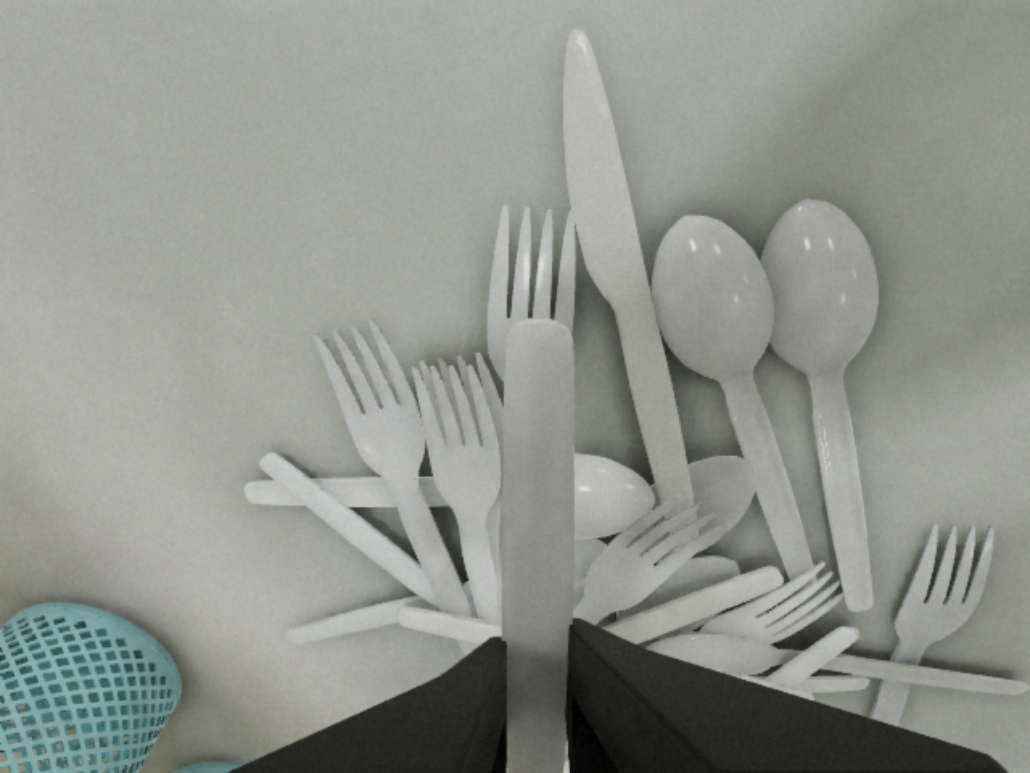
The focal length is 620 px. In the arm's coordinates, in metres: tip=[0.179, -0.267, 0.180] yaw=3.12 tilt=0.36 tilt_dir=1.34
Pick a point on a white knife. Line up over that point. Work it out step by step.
White knife: pixel (647, 358)
Spot straight below the gripper: (551, 380)
Offset right in the picture ≈ 0.030 m
Offset up in the picture ≈ 0.013 m
Picture right, in the arm's axes = (cos(yaw), sin(yaw)) = (cos(3.12), sin(3.12)) = (-1.000, 0.022)
Picture up, in the arm's axes = (-sin(yaw), cos(yaw)) = (-0.022, -1.000)
Move = offset right · picture right + offset up · picture up = 0.030 · (-1.000, 0.022) + 0.013 · (-0.022, -1.000) = (-0.030, -0.012) m
Goal = tip + move = (0.179, -0.267) + (-0.030, -0.012) = (0.149, -0.279) m
Length of the move = √((-0.030)² + (-0.012)²) = 0.032 m
Lined up to begin with (within 0.02 m)? 0.032 ≥ 0.02, so no
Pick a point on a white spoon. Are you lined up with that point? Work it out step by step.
White spoon: pixel (836, 305)
Spot straight below the gripper: (551, 380)
Offset right in the picture ≈ 0.080 m
Offset up in the picture ≈ 0.032 m
Picture right, in the arm's axes = (cos(yaw), sin(yaw)) = (cos(3.12), sin(3.12)) = (-1.000, 0.022)
Picture up, in the arm's axes = (-sin(yaw), cos(yaw)) = (-0.022, -1.000)
Move = offset right · picture right + offset up · picture up = 0.080 · (-1.000, 0.022) + 0.032 · (-0.022, -1.000) = (-0.081, -0.030) m
Goal = tip + move = (0.179, -0.267) + (-0.081, -0.030) = (0.098, -0.297) m
Length of the move = √((-0.081)² + (-0.030)²) = 0.086 m
Lined up (within 0.02 m)? 0.086 ≥ 0.02, so no
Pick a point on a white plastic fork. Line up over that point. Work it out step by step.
White plastic fork: pixel (750, 628)
Spot straight below the gripper: (551, 380)
Offset right in the picture ≈ 0.078 m
Offset up in the picture ≈ -0.097 m
Picture right, in the arm's axes = (cos(yaw), sin(yaw)) = (cos(3.12), sin(3.12)) = (-1.000, 0.022)
Picture up, in the arm's axes = (-sin(yaw), cos(yaw)) = (-0.022, -1.000)
Move = offset right · picture right + offset up · picture up = 0.078 · (-1.000, 0.022) + (-0.097) · (-0.022, -1.000) = (-0.076, 0.099) m
Goal = tip + move = (0.179, -0.267) + (-0.076, 0.099) = (0.103, -0.168) m
Length of the move = √((-0.076)² + 0.099²) = 0.125 m
Lined up to begin with (within 0.02 m)? 0.125 ≥ 0.02, so no
